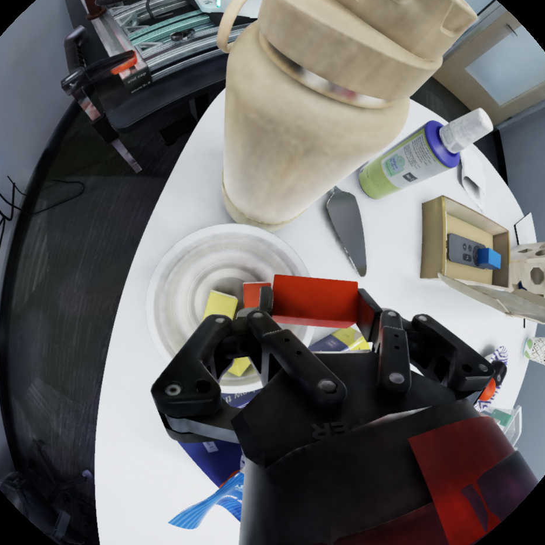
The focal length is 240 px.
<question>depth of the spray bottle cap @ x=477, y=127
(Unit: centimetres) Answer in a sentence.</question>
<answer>In camera coordinates, the spray bottle cap @ x=477, y=127 has a depth of 11.9 centimetres.</answer>
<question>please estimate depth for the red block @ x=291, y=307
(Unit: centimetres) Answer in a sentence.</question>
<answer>The distance between the lens and the red block @ x=291, y=307 is 15.5 centimetres.</answer>
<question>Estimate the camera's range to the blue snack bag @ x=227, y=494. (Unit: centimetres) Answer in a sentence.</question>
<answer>The estimated depth of the blue snack bag @ x=227, y=494 from the camera is 16.7 centimetres.</answer>
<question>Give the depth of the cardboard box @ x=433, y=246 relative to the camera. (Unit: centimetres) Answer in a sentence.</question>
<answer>The cardboard box @ x=433, y=246 appears at a camera distance of 29.3 centimetres.</answer>
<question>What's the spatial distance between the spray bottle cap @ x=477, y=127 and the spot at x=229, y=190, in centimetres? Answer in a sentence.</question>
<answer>The segment joining the spray bottle cap @ x=477, y=127 and the spot at x=229, y=190 has a length of 22.3 centimetres.</answer>
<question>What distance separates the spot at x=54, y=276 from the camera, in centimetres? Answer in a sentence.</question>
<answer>The distance from the camera to the spot at x=54, y=276 is 85.1 centimetres.</answer>
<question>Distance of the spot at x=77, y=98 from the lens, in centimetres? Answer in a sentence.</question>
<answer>In this image, the depth of the spot at x=77, y=98 is roughly 18.5 centimetres.</answer>
